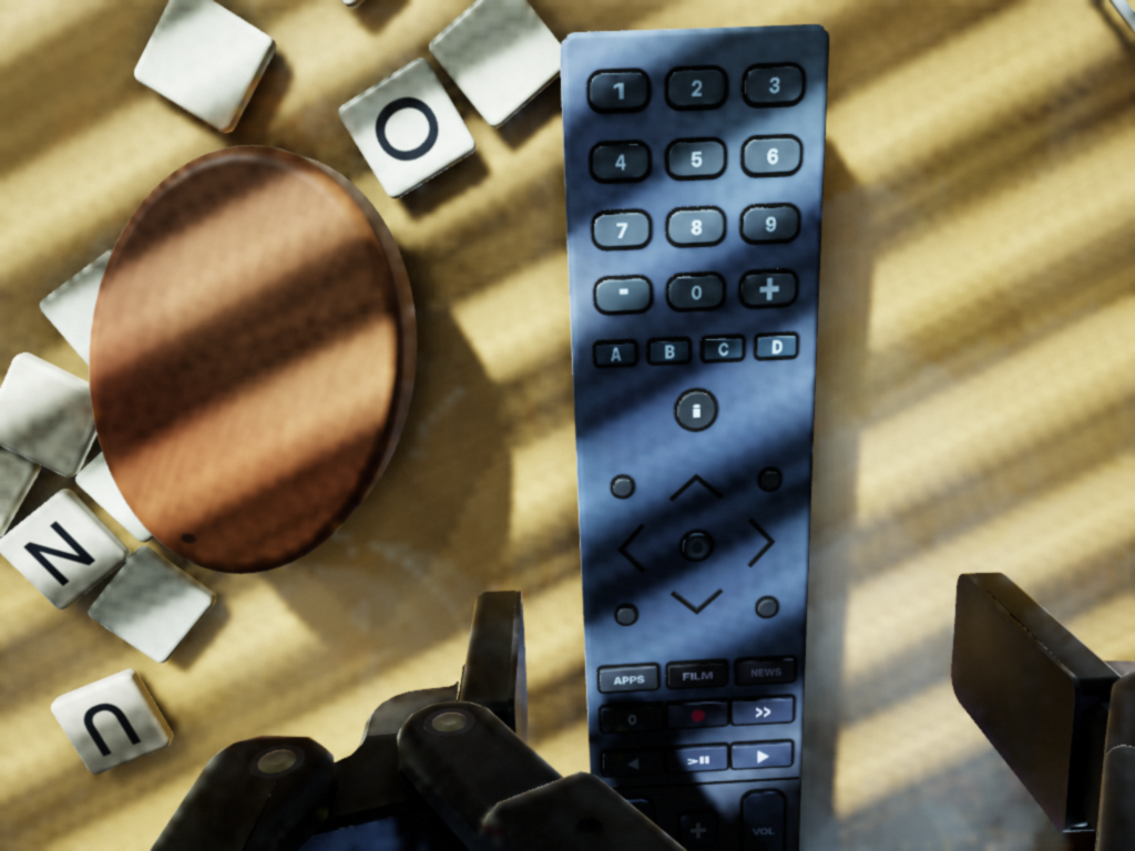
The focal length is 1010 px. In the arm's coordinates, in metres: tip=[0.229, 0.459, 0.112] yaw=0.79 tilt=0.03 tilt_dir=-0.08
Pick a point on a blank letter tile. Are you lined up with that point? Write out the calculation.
Blank letter tile: at (514, 41)
Spot straight below the gripper: (708, 567)
Offset right in the picture ~ -0.032 m
Offset up in the picture ~ 0.095 m
Picture right, in the arm's axes = (cos(yaw), sin(yaw)) = (cos(0.79), sin(0.79)) = (0.704, 0.710)
Picture up, in the arm's axes = (-sin(yaw), cos(yaw)) = (-0.710, 0.704)
Move = offset right * picture right + offset up * picture up = -0.032 * (0.704, 0.710) + 0.095 * (-0.710, 0.704) = (-0.090, 0.044) m
Goal = tip + move = (0.229, 0.459) + (-0.090, 0.044) = (0.139, 0.503) m
Length of the move = sqrt((-0.090)**2 + 0.044**2) = 0.100 m
Lined up (within 0.02 m)? 0.100 >= 0.02, so no
